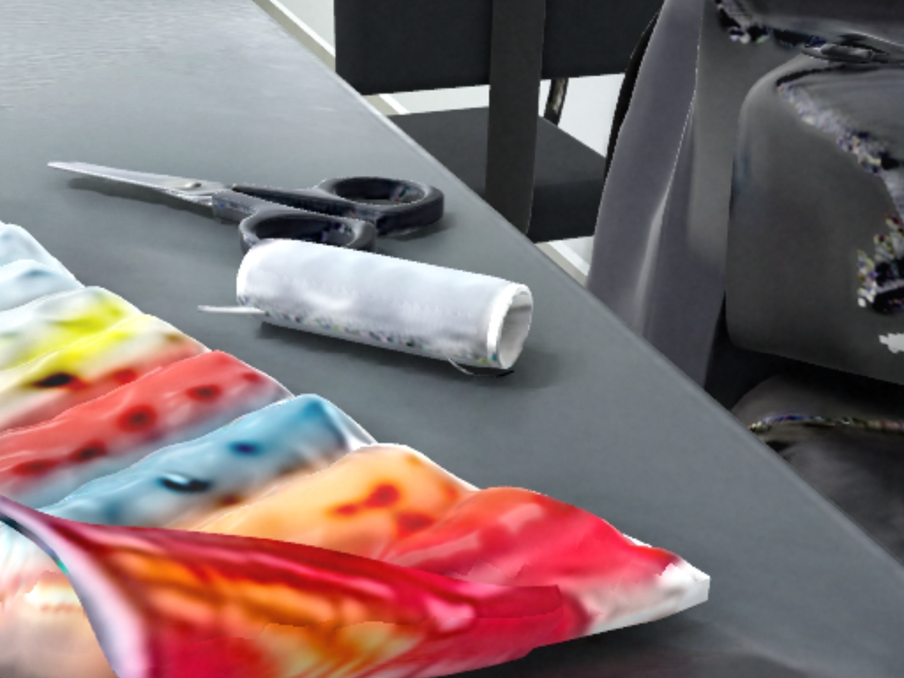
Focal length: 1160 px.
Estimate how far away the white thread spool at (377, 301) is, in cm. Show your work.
Real span ≈ 5.8 cm
Edge pixels: (240, 270), (527, 336)
Apparent span = √((527 - 240)² + (336 - 270)²) = 294 px
Depth = focal length × real span / apparent span = 1160 × 5.8 / 294 = 22.9 cm
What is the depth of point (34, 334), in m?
0.19
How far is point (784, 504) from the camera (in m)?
0.18
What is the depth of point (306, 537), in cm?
13.9
